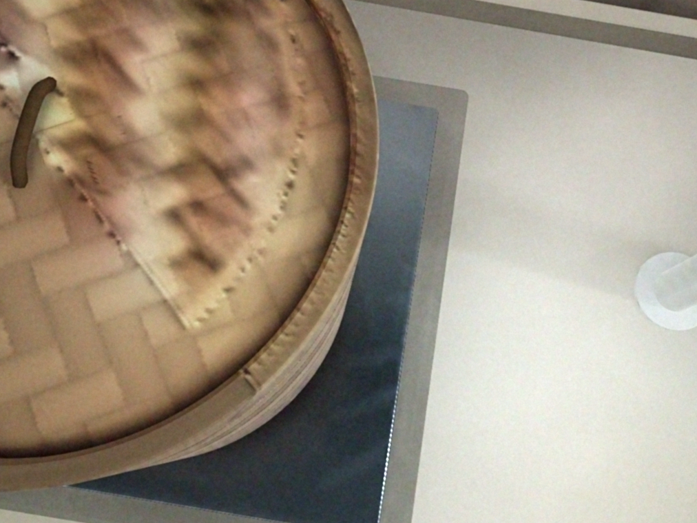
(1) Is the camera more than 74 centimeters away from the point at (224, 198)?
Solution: no
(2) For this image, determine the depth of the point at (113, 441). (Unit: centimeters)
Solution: 27.5
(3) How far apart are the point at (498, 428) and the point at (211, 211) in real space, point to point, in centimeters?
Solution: 30.1
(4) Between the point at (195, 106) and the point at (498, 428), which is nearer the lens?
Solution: point at (195, 106)
